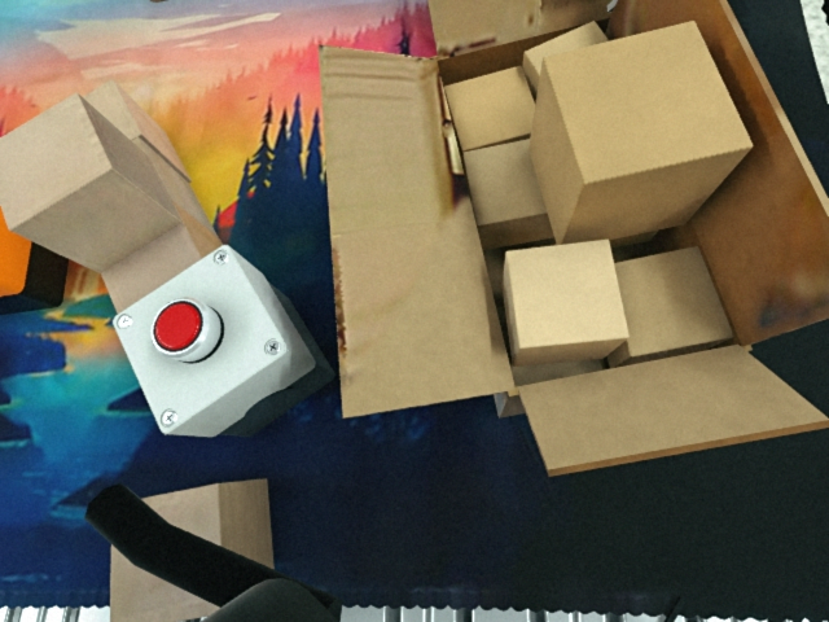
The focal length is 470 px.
closer to camera (the boxed wooden block @ x=608, y=139 vs the wooden block @ x=106, y=213):
the boxed wooden block
breadth of the white button box @ x=197, y=334:
10.3 centimetres
d(the white button box @ x=197, y=334, the wooden block @ x=106, y=213):
9.5 centimetres
